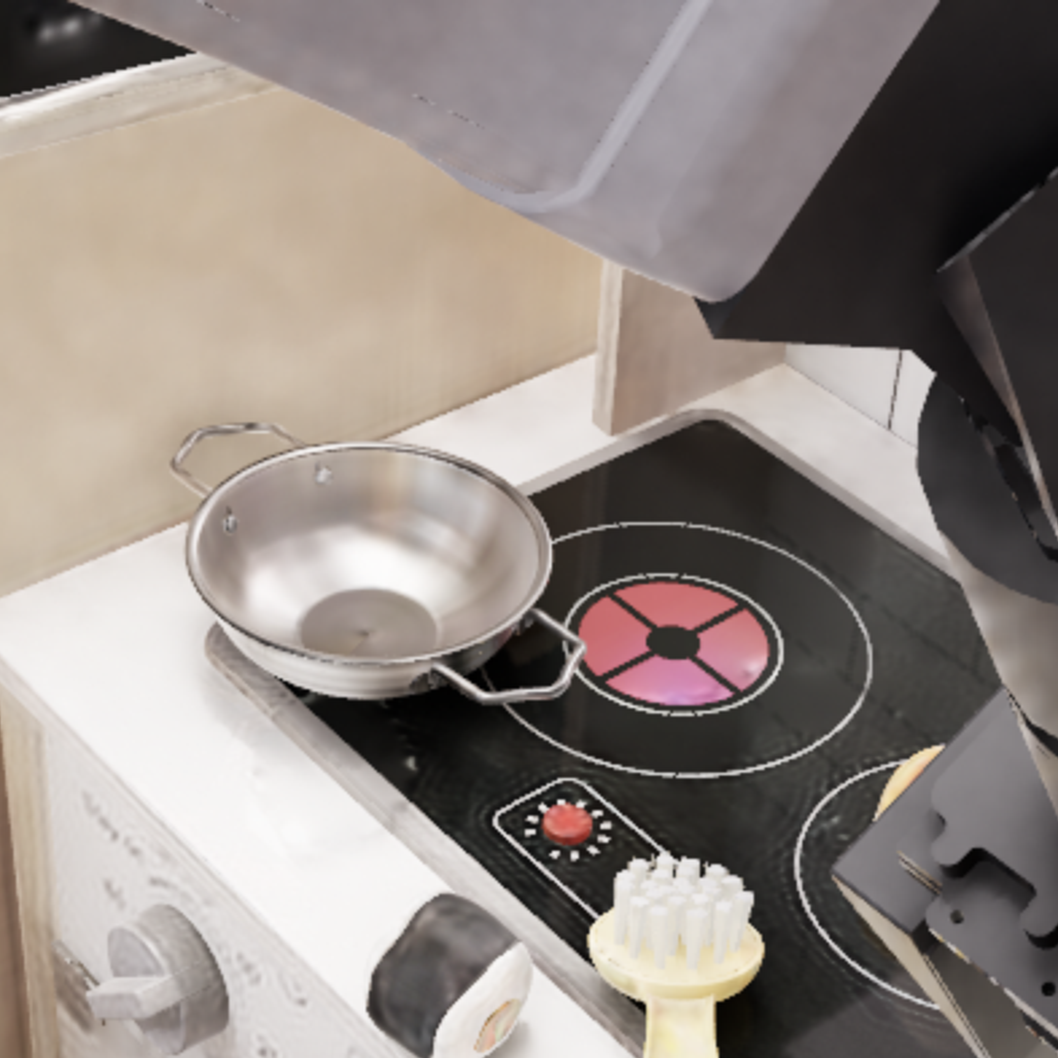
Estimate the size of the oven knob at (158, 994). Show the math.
Real size ≈ 3.7 cm
Edges: (121, 920), (186, 1049)
Apparent size = √((186 - 121)² + (1049 - 920)²) = 144 px
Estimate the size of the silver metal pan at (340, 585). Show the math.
Real size ≈ 9.4 cm
Edges: (186, 541), (538, 595)
Apparent size = √((538 - 186)² + (595 - 541)²) = 356 px
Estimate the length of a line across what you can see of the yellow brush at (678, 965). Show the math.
Real size ≈ 3.7 cm
Edges: (595, 965), (758, 965)
Apparent size = 758 - 595 = 163 px
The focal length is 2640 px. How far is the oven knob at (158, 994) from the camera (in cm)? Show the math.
Depth = focal length · real size / apparent size = 2640 · 3.7 / 144 = 67.8 cm
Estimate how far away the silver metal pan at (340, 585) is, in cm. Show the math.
Depth = focal length · real size / apparent size = 2640 · 9.4 / 356 = 69.7 cm
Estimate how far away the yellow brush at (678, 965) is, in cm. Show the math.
Depth = focal length · real size / apparent size = 2640 · 3.7 / 163 = 59.9 cm
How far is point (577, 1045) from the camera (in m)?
0.604
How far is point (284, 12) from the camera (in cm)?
27.0
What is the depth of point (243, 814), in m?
0.663
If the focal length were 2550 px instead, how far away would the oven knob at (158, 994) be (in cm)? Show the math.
Depth = focal length · real size / apparent size = 2550 · 3.7 / 144 = 65.5 cm
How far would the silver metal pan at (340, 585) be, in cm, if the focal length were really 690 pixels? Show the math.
Depth = focal length · real size / apparent size = 690 · 9.4 / 356 = 18.2 cm
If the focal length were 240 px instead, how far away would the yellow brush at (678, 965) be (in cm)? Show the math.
Depth = focal length · real size / apparent size = 240 · 3.7 / 163 = 5.4 cm
